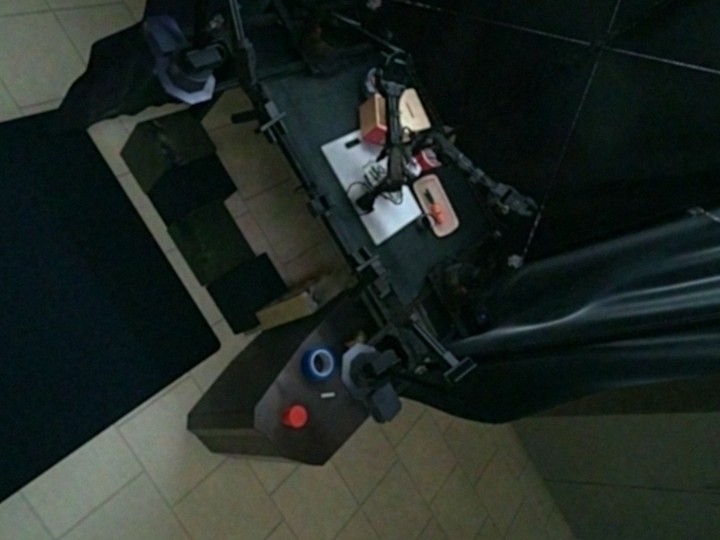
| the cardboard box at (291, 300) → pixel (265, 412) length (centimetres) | 42 |
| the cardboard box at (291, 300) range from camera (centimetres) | 172 |
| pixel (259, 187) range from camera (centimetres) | 231 |
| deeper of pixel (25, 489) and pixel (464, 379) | pixel (25, 489) |
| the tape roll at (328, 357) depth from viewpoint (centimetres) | 159 |
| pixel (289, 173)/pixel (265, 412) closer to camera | pixel (265, 412) |
